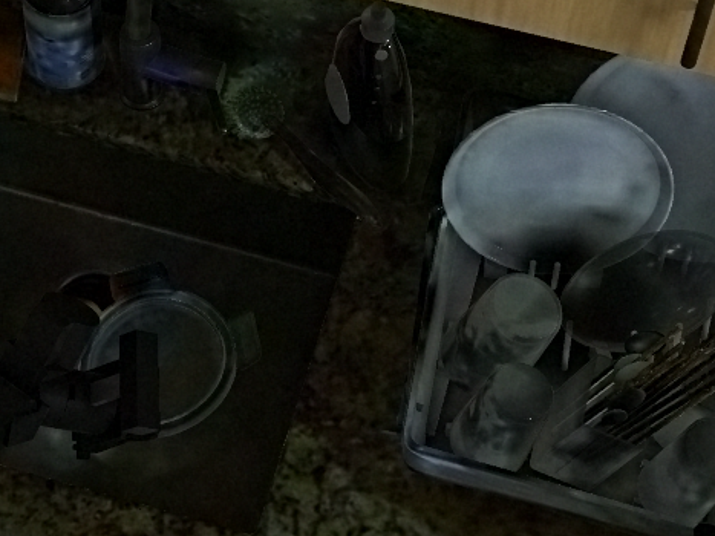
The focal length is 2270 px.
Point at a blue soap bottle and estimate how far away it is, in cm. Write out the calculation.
Location: (72, 3)
Edge pixels: (24, 23), (102, 17)
Span in pixels = sqrt((102 - 24)^2 + (23 - 17)^2) = 78 px
Actual span: about 8.0 cm
Depth = focal length * actual span / span in pixels = 2270 * 8.0 / 78 = 232.8 cm
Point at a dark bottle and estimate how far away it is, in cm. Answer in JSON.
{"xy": [359, 97], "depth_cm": 221.9}
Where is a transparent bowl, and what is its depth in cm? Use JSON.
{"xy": [686, 290], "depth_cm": 209.0}
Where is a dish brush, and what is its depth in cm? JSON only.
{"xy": [259, 107], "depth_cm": 235.2}
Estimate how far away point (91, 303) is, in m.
2.40
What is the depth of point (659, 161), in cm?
214.8
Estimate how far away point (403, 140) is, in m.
2.25
